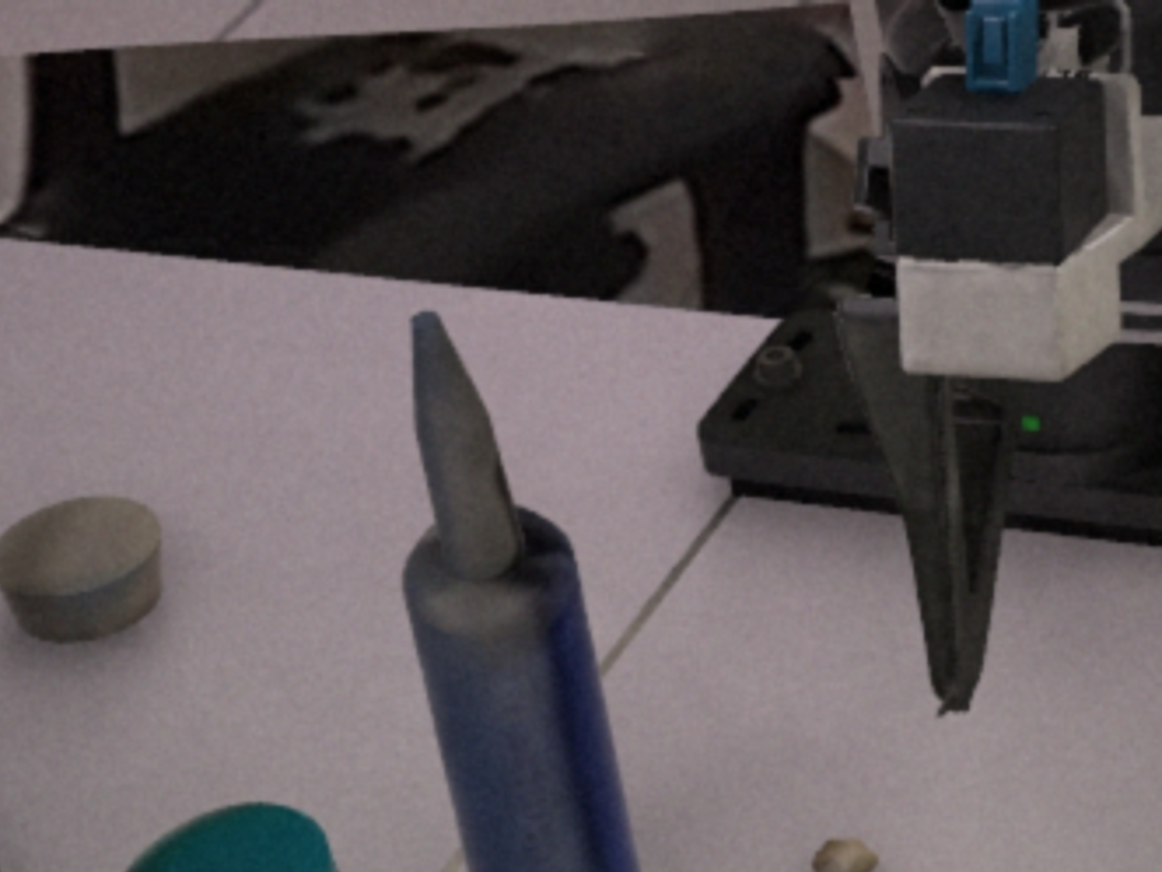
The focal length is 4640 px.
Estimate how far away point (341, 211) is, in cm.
211.8
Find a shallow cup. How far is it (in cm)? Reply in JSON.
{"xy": [99, 544], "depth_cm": 121.0}
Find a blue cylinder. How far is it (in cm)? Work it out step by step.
Location: (540, 656)
Edge pixels: (424, 679), (591, 640)
Size in the image = sqrt((591 - 424)^2 + (679 - 640)^2) = 171 px
True size ≈ 3.7 cm
Depth = focal length * true size / size in the image = 4640 * 3.7 / 171 = 100.4 cm
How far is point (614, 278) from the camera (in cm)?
207.1
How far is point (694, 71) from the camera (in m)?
2.122
